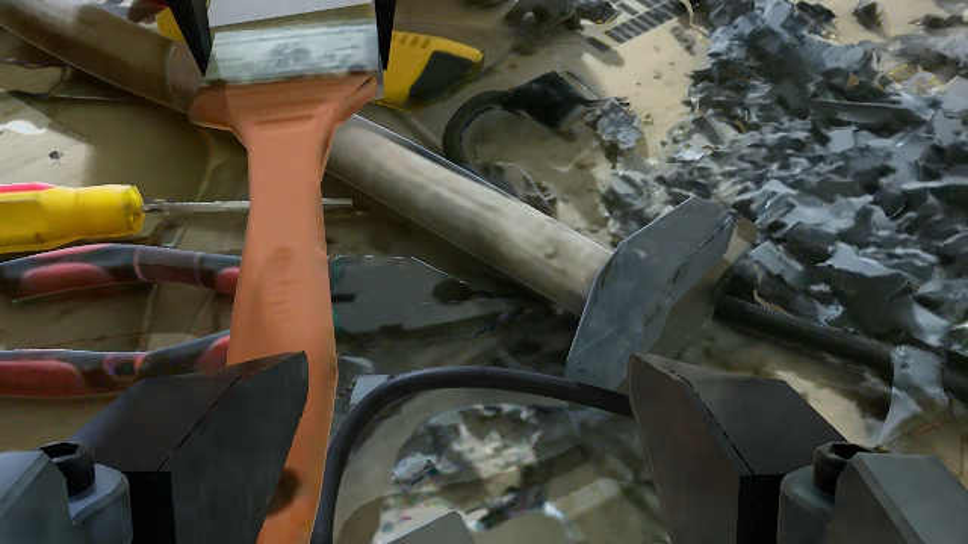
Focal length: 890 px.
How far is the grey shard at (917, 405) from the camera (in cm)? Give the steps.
Real span ≈ 2.0 cm
Edge pixels: (890, 399), (946, 412)
Span in the image = √((946 − 890)² + (412 − 399)²) = 57 px
Distance = focal length × real span / span in the image = 890 × 2.0 / 57 = 31.2 cm
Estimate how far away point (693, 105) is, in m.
0.400
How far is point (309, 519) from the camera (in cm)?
15.6
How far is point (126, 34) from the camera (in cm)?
38.6
